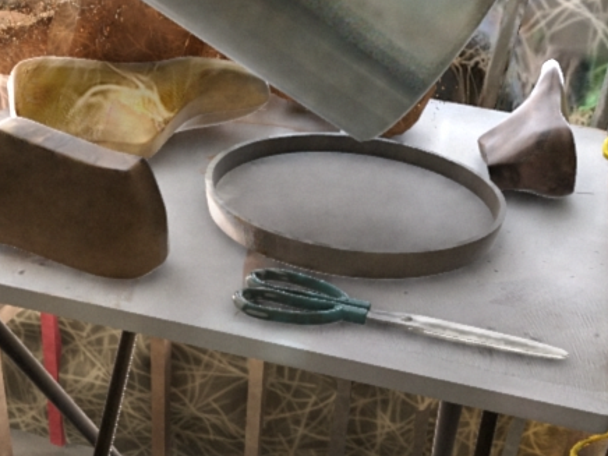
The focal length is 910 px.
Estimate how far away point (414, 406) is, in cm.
135.1
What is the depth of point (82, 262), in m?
0.605
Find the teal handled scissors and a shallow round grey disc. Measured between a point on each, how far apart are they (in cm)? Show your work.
Teal handled scissors: at (342, 304), depth ≈ 59.8 cm
Shallow round grey disc: at (426, 202), depth ≈ 75.8 cm
Gap across the image ≈ 11.5 cm
Depth gap = 75.8 - 59.8 = 16.0 cm
Straight-line distance = √(gap across the image² + depth gap²) = √(11.5² + 16.0²) = 19.7 cm
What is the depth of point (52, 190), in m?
0.591
